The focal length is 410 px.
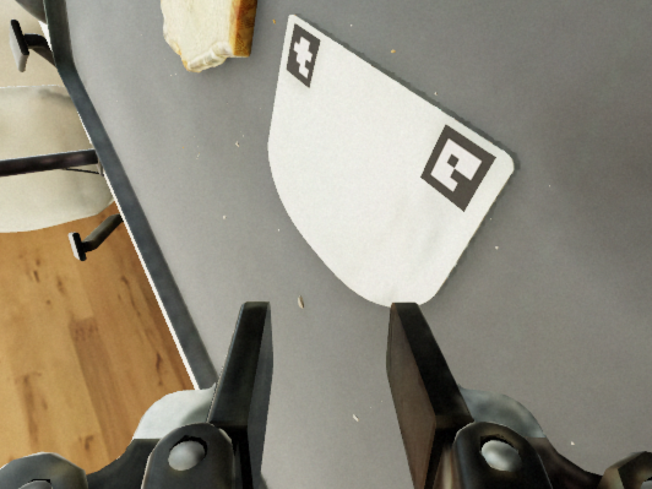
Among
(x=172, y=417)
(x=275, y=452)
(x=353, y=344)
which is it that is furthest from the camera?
(x=275, y=452)

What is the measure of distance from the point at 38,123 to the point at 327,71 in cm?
159.7

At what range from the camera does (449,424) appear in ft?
0.217

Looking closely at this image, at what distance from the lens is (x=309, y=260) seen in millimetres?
215

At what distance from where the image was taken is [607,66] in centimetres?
9.3

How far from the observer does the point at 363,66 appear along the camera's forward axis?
14.6 centimetres

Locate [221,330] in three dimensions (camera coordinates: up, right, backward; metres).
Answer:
(-0.079, -0.097, -0.368)

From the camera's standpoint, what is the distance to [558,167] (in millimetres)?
107

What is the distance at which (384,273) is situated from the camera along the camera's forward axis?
16.7 cm

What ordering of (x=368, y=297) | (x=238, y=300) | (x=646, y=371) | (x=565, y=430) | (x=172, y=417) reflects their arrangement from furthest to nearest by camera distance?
(x=238, y=300)
(x=368, y=297)
(x=565, y=430)
(x=646, y=371)
(x=172, y=417)

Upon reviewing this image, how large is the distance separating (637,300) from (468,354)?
5.8 cm

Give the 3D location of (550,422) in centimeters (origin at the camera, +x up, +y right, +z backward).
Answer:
(-5.5, 6.9, -12.8)

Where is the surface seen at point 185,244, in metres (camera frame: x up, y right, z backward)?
(0.000, -0.136, -0.387)

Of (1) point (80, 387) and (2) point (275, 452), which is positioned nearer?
(2) point (275, 452)

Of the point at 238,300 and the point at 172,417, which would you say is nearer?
the point at 172,417

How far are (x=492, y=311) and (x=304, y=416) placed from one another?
0.589ft

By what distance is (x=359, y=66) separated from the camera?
0.485ft

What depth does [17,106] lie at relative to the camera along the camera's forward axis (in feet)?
4.353

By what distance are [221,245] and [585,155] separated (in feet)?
0.843

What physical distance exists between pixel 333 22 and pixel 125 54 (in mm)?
316

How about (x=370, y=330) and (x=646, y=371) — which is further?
(x=370, y=330)

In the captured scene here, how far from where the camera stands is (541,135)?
108mm
